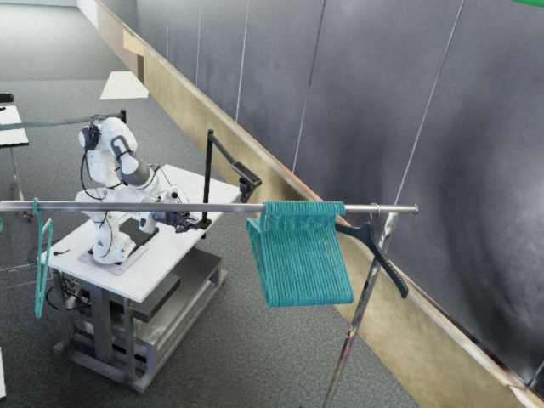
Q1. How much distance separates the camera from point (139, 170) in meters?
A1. 1.56m.

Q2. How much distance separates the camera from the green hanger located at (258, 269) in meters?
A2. 1.39m.

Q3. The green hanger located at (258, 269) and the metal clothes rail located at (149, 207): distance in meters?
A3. 0.39m.

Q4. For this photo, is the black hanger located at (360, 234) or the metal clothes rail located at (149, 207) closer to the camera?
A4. The metal clothes rail.

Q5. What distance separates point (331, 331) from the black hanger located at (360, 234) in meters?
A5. 1.80m.

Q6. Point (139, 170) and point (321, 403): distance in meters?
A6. 1.81m.

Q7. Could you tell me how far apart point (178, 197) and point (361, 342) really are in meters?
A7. 1.93m.

